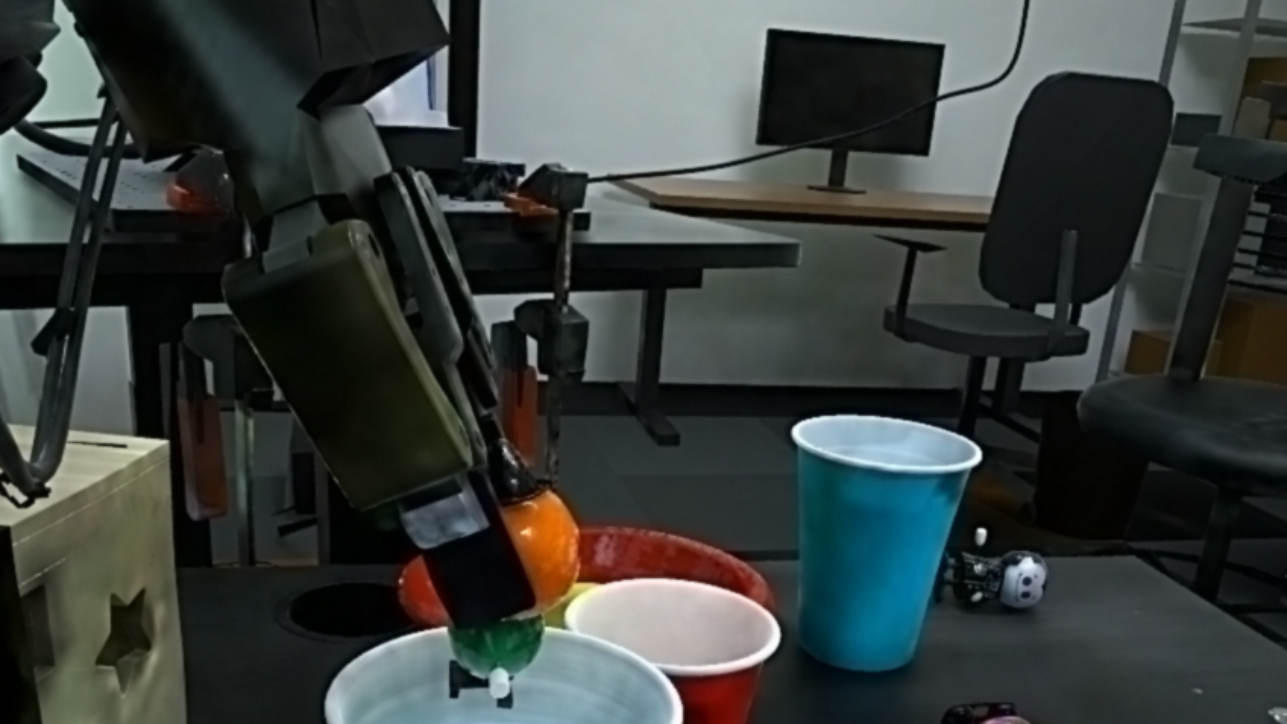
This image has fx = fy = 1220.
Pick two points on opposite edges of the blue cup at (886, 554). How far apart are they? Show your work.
Physical size ≈ 13.8 cm
Endpoints: (886, 417), (886, 670)
Size in the image = 670 − 417 = 253 px
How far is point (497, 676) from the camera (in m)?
0.303
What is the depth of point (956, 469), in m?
0.584
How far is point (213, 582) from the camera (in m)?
0.684
